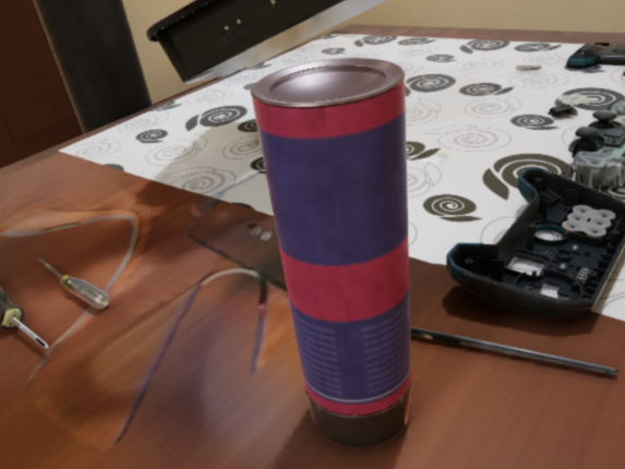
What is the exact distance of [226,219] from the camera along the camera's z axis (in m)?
0.48

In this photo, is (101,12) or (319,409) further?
(101,12)

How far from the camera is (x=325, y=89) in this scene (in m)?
0.20

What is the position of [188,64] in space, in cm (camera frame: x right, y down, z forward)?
(-11.3, -15.4, 48.5)

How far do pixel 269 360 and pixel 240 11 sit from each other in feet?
0.98

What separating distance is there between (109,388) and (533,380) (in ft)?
0.81

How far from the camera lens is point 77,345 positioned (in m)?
0.36

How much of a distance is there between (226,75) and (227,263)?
288 mm

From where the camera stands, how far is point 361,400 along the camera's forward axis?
242 mm

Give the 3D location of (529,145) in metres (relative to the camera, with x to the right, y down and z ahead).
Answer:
(0.217, -0.089, 0.531)

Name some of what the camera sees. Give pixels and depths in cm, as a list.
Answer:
- black controller back shell [617,51]: 70.9 cm
- controller circuit board [597,163]: 44.1 cm

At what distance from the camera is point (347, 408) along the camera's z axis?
245mm

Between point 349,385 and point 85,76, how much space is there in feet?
2.60

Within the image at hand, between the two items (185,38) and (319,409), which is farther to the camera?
(185,38)

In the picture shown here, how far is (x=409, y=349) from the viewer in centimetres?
24.8

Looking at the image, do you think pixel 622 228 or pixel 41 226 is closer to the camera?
pixel 622 228

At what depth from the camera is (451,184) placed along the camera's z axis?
482 mm

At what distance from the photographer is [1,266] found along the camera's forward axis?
1.492ft
